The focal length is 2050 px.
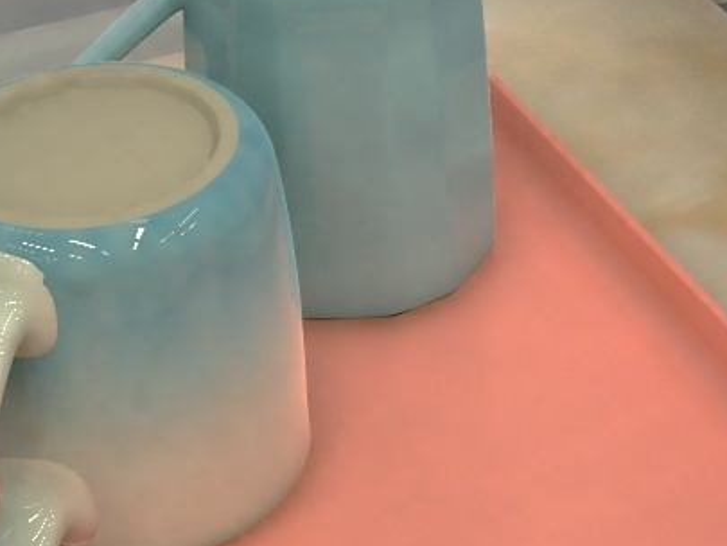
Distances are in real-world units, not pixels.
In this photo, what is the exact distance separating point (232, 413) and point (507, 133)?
0.181 meters

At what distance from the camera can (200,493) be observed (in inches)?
18.20

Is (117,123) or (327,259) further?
(327,259)

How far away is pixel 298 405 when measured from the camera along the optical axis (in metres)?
0.483

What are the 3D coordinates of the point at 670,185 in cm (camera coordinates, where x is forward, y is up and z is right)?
(59.6, 2.5, 8.8)

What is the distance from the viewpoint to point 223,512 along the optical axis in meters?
0.470

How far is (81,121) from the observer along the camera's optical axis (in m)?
0.463

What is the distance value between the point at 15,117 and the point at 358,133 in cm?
9.0

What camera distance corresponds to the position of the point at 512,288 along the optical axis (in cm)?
55.2

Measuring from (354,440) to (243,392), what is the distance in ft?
0.185

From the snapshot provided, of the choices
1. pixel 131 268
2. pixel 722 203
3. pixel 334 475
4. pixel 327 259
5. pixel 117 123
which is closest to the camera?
pixel 131 268

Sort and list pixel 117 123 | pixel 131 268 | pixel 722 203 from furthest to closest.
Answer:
pixel 722 203
pixel 117 123
pixel 131 268

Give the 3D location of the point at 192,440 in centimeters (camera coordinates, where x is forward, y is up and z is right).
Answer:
(45.3, -3.7, -3.8)

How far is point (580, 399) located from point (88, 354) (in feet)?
0.456

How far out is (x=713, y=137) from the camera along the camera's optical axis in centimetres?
61.6

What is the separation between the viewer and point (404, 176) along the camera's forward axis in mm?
520

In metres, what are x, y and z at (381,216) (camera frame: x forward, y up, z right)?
(0.524, 0.014, 0.005)

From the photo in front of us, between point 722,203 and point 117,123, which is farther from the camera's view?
point 722,203

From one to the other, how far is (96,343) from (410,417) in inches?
4.18

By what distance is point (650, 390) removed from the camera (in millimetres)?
515

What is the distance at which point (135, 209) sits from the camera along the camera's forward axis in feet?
1.411

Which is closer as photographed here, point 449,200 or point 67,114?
point 67,114

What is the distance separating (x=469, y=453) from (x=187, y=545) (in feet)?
0.245
